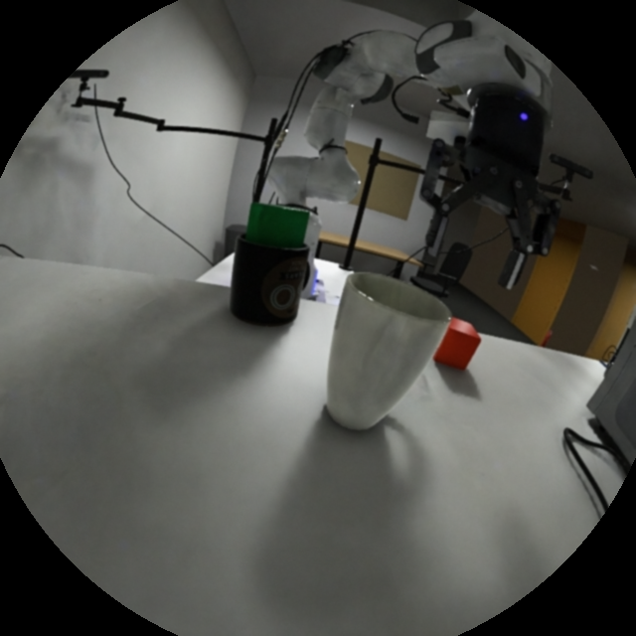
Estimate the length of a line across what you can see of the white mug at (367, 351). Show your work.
Actual size ~ 5.9 cm
Edge pixels: (331, 340), (423, 370)
Size in pixels = sqrt((423 - 331)**2 + (370 - 340)**2) = 97 px
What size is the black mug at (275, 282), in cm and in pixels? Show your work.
Actual size ~ 8.8 cm
Edge pixels: (231, 276), (304, 287)
Size in pixels = sqrt((304 - 231)**2 + (287 - 276)**2) = 74 px
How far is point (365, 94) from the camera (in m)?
0.41
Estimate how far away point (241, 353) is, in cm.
21.8
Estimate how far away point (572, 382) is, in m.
0.31
